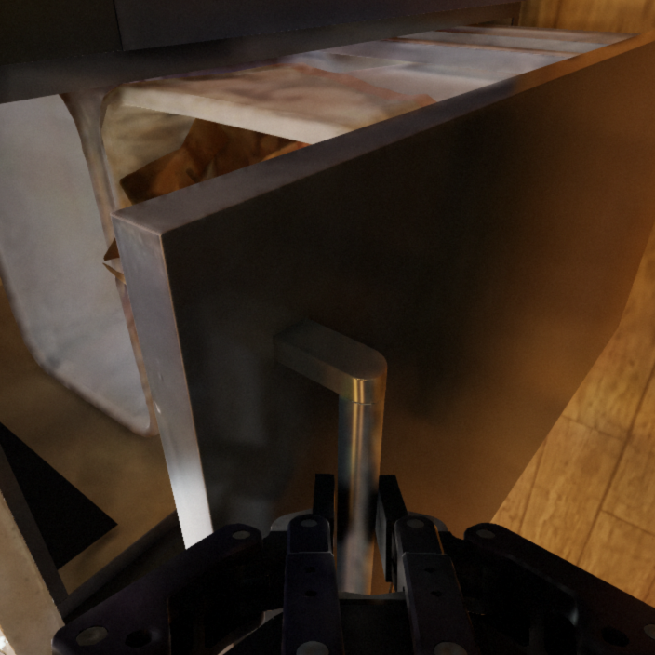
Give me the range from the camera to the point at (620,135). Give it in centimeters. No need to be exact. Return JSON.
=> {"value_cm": 42}
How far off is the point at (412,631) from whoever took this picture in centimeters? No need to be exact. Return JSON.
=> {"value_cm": 11}
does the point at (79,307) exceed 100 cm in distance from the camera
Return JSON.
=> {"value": false}
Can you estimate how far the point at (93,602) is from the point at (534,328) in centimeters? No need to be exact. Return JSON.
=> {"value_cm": 44}
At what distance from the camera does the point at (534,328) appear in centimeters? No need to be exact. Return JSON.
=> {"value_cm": 42}
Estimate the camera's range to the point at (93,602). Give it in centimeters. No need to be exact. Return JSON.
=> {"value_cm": 49}
